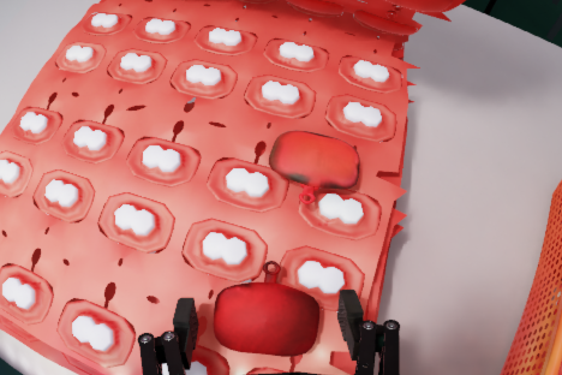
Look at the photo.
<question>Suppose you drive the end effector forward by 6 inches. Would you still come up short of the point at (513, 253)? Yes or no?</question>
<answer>No</answer>
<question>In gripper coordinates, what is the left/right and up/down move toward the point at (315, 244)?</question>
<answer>1.1 inches to the right, 0.6 inches up</answer>
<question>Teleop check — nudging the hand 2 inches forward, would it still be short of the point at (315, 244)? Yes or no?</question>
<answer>No</answer>
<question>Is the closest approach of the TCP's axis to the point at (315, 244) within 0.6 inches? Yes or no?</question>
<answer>No</answer>
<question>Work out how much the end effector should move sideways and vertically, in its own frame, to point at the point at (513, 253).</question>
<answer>8.6 inches to the right, 1.4 inches down</answer>
